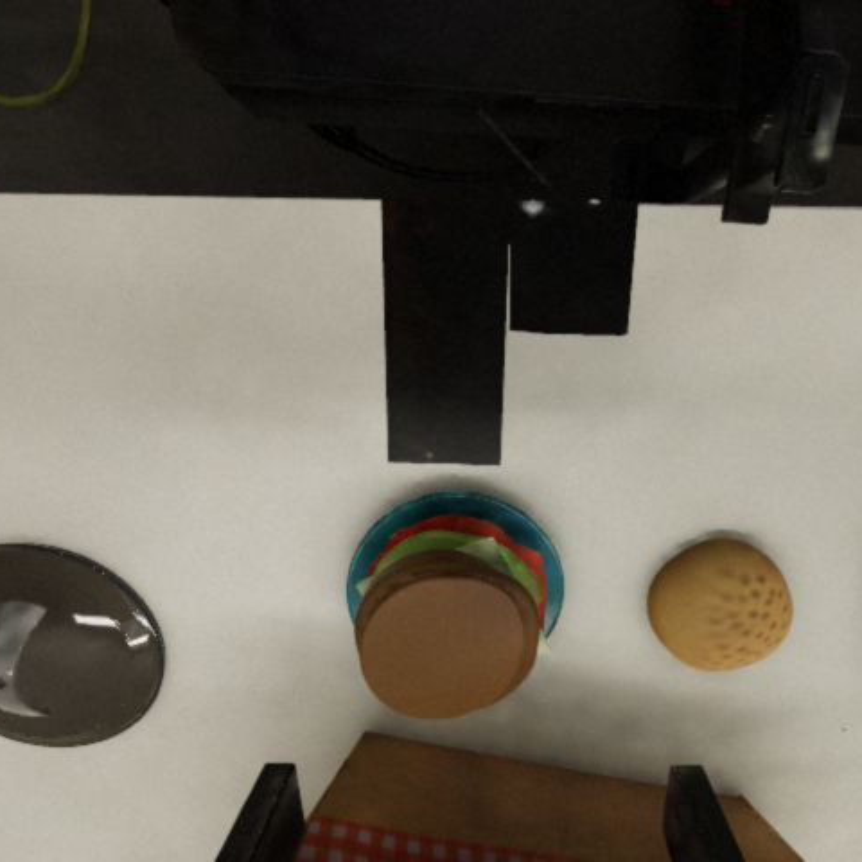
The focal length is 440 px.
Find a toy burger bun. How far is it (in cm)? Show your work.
Location: (744, 597)
Edge pixels: (657, 637), (782, 574)
Size in pixels = √((782 − 657)² + (637 − 574)²) = 140 px
Real size ≈ 6.3 cm
Distance from the camera = focal length × real size ÷ size in pixels = 440 × 6.3 ÷ 140 = 19.8 cm
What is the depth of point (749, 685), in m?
0.232
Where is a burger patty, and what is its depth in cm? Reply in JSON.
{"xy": [426, 566], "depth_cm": 16.1}
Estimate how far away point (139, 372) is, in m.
0.181
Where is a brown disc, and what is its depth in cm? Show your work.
Location: (430, 640)
Edge pixels: (359, 646), (524, 646)
Size in pixels = 524 − 359 = 165 px
Real size ≈ 6.2 cm
Distance from the camera = focal length × real size ÷ size in pixels = 440 × 6.2 ÷ 165 = 16.5 cm
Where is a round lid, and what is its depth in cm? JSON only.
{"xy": [24, 649], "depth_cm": 19.7}
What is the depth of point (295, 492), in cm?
19.6
